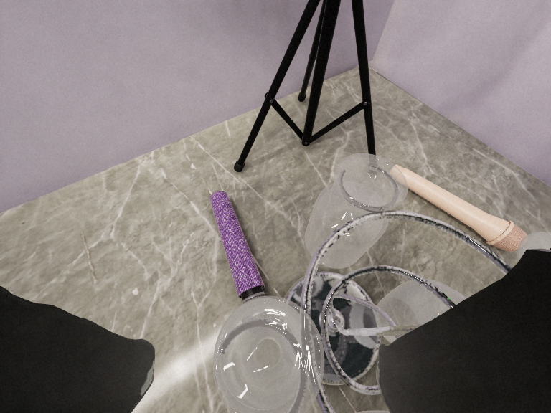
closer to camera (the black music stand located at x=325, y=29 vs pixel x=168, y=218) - the black music stand located at x=325, y=29
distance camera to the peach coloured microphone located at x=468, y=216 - 40.2 centimeters
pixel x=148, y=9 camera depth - 33.1 centimeters
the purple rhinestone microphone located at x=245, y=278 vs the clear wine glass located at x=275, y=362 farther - the purple rhinestone microphone
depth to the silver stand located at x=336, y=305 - 32.9 centimeters
